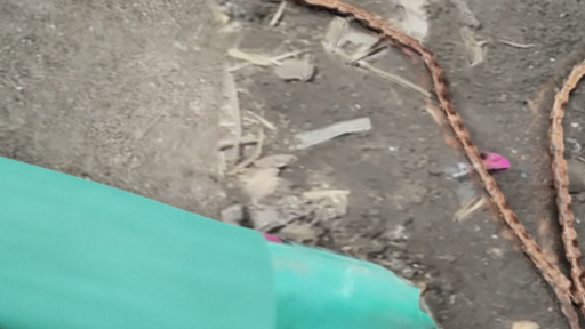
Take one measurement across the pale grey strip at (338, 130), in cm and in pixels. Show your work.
True size ≈ 5.8 cm
Opposite edges: (294, 144), (370, 120)
Size in pixels = √((370 - 294)² + (144 - 120)²) = 80 px
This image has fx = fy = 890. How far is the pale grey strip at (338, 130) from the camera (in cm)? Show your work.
Depth = focal length × true size / size in pixels = 890 × 5.8 / 80 = 64.5 cm
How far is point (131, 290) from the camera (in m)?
0.595
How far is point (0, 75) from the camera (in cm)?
67.7
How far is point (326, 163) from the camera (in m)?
0.655
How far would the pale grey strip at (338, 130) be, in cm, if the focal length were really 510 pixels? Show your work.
Depth = focal length × true size / size in pixels = 510 × 5.8 / 80 = 37.0 cm
